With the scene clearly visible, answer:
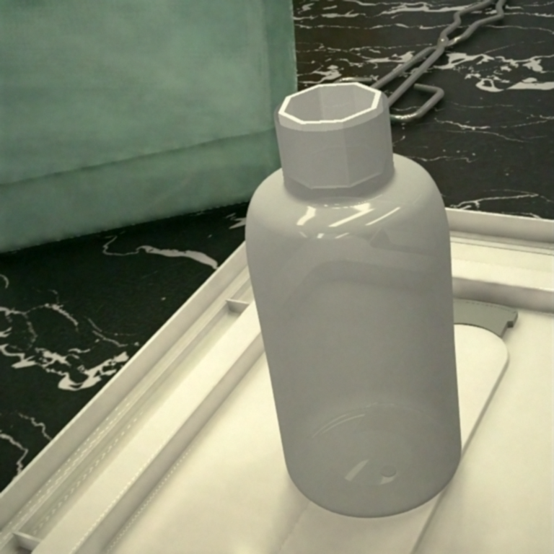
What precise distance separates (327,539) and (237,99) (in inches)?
9.04

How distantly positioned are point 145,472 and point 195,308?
9.2 centimetres

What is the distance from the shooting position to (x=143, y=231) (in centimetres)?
49.5

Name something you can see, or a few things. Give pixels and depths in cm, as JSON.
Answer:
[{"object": "white bottle", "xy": [373, 219], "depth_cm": 25.3}]

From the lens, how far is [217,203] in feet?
1.618

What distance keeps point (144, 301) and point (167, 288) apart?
0.013 metres

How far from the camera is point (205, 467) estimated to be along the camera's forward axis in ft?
1.107

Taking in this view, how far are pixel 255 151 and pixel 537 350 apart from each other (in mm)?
180

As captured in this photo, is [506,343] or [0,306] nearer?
[506,343]

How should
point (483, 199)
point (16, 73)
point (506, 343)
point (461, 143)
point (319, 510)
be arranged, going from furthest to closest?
point (461, 143)
point (483, 199)
point (16, 73)
point (506, 343)
point (319, 510)

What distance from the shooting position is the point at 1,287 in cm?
46.9

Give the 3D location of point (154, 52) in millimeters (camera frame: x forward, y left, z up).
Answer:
(436, 55, 101)

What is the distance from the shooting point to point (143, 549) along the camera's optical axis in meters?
0.310

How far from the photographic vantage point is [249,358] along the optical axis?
1.244ft

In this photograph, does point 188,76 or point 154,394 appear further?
point 188,76

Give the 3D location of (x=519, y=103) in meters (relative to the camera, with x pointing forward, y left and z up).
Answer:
(0.560, -0.140, 0.100)

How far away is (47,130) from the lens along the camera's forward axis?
0.449 metres

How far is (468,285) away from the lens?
39.6 cm
